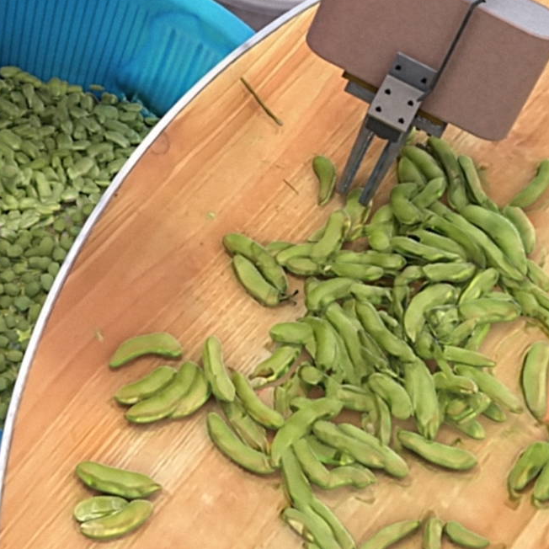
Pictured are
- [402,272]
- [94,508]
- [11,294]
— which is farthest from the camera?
[11,294]

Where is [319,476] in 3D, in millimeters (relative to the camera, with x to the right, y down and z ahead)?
(28, 124, 1807)

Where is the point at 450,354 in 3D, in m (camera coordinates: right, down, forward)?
(0.111, 0.051, 1.859)

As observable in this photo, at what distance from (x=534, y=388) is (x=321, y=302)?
150 millimetres

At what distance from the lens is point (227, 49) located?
2.22 meters

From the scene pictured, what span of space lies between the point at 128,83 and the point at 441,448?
1.800ft

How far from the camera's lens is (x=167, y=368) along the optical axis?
1.83 m

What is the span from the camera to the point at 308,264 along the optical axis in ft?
6.20

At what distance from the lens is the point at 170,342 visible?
183.8cm

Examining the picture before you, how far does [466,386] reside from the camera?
1840 mm

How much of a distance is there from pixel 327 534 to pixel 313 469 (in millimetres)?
41

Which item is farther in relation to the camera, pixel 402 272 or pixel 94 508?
pixel 402 272

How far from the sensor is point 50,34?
224.5cm

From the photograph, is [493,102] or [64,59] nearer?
[493,102]

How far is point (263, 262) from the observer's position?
1883mm

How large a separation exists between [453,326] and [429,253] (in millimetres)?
53

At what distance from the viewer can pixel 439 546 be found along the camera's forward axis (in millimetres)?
1806

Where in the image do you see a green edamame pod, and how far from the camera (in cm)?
[322, 249], 189.1 cm
